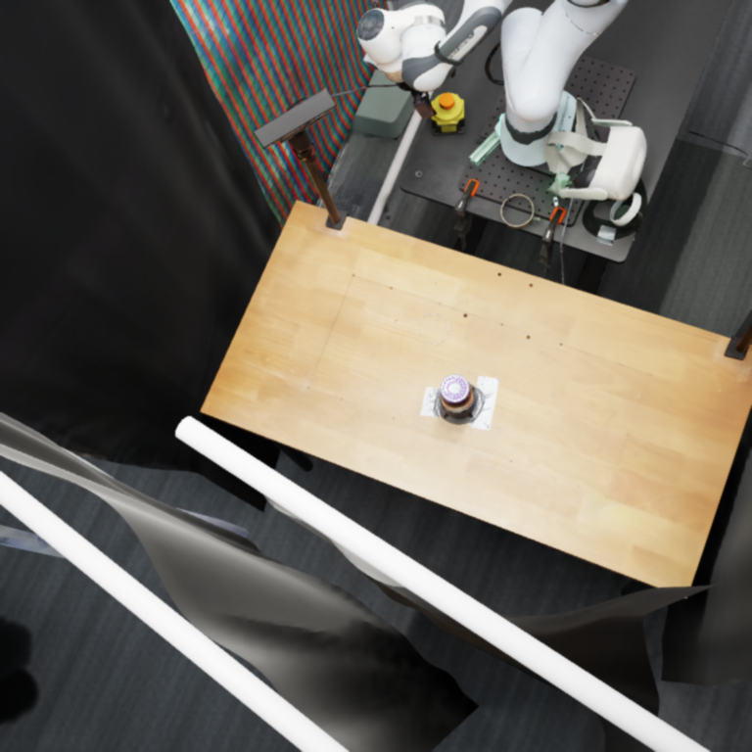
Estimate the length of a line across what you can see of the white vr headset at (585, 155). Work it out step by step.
Actual size: about 23.8 cm
Edge pixels: (547, 137), (638, 180)
Apparent size = sqrt((638 - 547)^2 + (180 - 137)^2) = 101 px
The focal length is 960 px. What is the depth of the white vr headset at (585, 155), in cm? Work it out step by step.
Depth = focal length * actual size / apparent size = 960 * 23.8 / 101 = 226.2 cm
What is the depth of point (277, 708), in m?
0.90
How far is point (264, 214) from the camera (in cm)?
278.8
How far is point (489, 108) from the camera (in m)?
2.48
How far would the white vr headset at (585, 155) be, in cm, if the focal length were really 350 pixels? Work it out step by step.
Depth = focal length * actual size / apparent size = 350 * 23.8 / 101 = 82.5 cm
